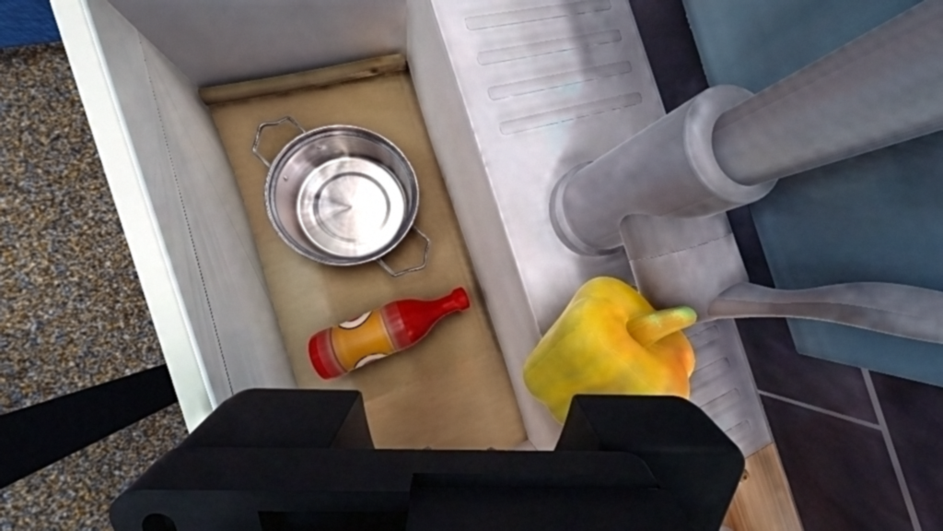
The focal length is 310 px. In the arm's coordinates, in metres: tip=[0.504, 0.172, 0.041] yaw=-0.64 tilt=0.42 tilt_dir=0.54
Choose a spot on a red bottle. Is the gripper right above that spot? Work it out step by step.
Red bottle: at (389, 324)
Where the gripper would land: (439, 389)
Gap right in the image ≈ -0.038 m
Gap up in the image ≈ 0.053 m
Image right, in the arm's axes = (cos(yaw), sin(yaw)) = (cos(-0.64), sin(-0.64)) = (0.802, -0.597)
Image up, in the arm's axes = (-sin(yaw), cos(yaw)) = (0.597, 0.802)
Move = gap right * image right + gap up * image up = -0.038 * (0.802, -0.597) + 0.053 * (0.597, 0.802) = (0.001, 0.065) m
New position = tip + move = (0.504, 0.172) + (0.001, 0.065) = (0.505, 0.237) m
Length of the move = sqrt(0.001^2 + 0.065^2) = 0.065 m
Lined up (within 0.02 m)? 0.065 >= 0.02, so no
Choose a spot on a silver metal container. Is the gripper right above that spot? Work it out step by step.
Silver metal container: at (333, 171)
Where the gripper would land: (439, 389)
Gap right in the image ≈ -0.086 m
Gap up in the image ≈ 0.164 m
Image right, in the arm's axes = (cos(yaw), sin(yaw)) = (cos(-0.64), sin(-0.64)) = (0.802, -0.597)
Image up, in the arm's axes = (-sin(yaw), cos(yaw)) = (0.597, 0.802)
Move = gap right * image right + gap up * image up = -0.086 * (0.802, -0.597) + 0.164 * (0.597, 0.802) = (0.029, 0.183) m
New position = tip + move = (0.504, 0.172) + (0.029, 0.183) = (0.533, 0.355) m
Length of the move = sqrt(0.029^2 + 0.183^2) = 0.185 m
Lined up (within 0.02 m)? 0.185 >= 0.02, so no
